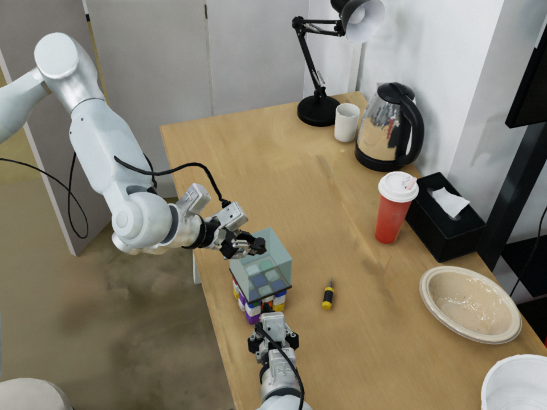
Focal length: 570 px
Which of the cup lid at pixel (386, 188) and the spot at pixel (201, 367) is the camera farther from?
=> the spot at pixel (201, 367)
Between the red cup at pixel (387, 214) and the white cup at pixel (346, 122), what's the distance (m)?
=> 0.41 meters
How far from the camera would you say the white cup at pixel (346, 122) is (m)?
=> 1.67 meters
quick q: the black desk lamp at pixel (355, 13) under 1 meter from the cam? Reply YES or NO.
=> NO
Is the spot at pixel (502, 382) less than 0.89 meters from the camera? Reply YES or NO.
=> NO
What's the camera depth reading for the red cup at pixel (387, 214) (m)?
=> 1.36 meters
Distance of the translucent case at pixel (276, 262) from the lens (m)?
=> 1.16 meters
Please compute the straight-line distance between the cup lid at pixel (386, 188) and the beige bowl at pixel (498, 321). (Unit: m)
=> 0.38 meters
